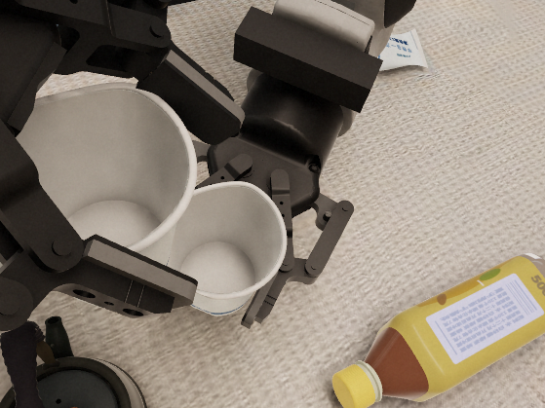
Operator: Where along the depth axis is the yellow drink bottle seen at <489, 322>, counting from the camera? I need it in mm.
Robot: 383 millimeters
Operator: What is the true 3D distance from the yellow drink bottle seen at <489, 322> to point <356, 277>? I need it in mm.
Robot: 115 millimeters
Operator: Camera-wise, point <356, 277> or point <328, 77>, which is closer?
Robot: Point <328, 77>
Operator: Of point <122, 178> and point <431, 301>, which one is farther from the camera?
Robot: Point <431, 301>
Operator: Please tell me the depth of point <307, 345> as seen from the camera. I need it in mm.
Robot: 411 millimeters
Operator: What's the distance to point <486, 162> from the camera position? I need it in mm.
Robot: 551 millimeters
Operator: how far between point <486, 162> and point <162, 230>
I need it in mm.
Robot: 472 millimeters
